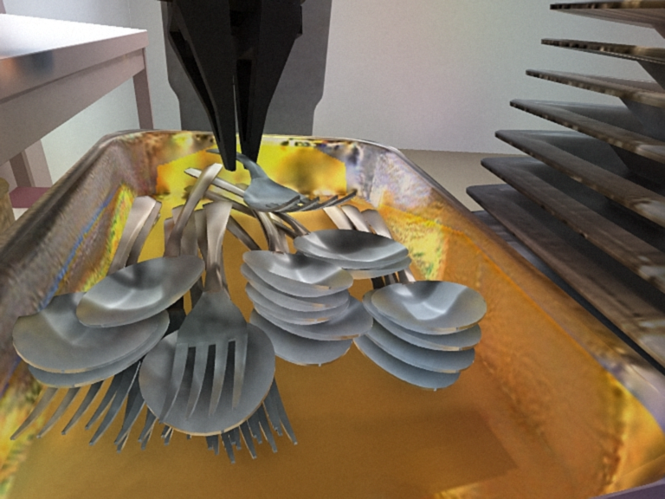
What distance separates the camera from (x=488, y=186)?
23.2 centimetres

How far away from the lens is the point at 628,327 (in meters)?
0.127

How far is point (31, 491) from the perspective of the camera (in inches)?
4.45

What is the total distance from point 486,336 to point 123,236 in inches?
7.53

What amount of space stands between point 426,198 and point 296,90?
30.2 cm

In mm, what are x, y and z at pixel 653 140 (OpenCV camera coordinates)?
(119, -40, 143)

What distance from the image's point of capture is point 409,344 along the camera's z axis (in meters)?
0.171

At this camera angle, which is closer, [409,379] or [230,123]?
[409,379]

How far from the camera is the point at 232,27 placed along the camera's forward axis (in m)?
0.207

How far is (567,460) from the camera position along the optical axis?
0.439ft

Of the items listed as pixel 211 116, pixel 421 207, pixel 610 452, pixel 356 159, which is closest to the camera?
pixel 610 452

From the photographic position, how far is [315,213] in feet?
0.970

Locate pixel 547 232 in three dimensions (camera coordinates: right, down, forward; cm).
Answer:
(10.3, -0.8, 18.4)

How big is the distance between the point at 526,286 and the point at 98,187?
0.732 feet

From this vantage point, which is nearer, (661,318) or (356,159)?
(661,318)

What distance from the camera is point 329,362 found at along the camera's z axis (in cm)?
13.6
